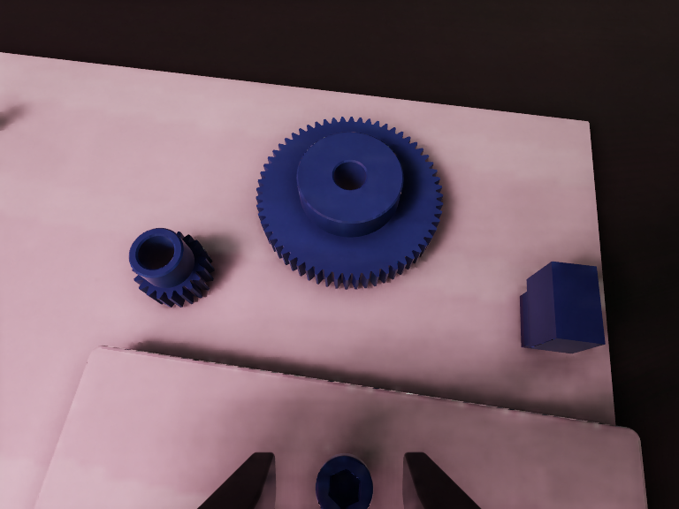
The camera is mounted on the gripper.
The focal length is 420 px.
Weighing the large blue gear against the point at <204, 120>, the one closer to the hand is the large blue gear.
Weighing the blue rectangular plug against the point at <83, 246>, the one closer to the hand is the blue rectangular plug.
In the wrist camera view, aligning the jaws with the point at <581, 368> takes a move of 74 mm right and 1 mm up.
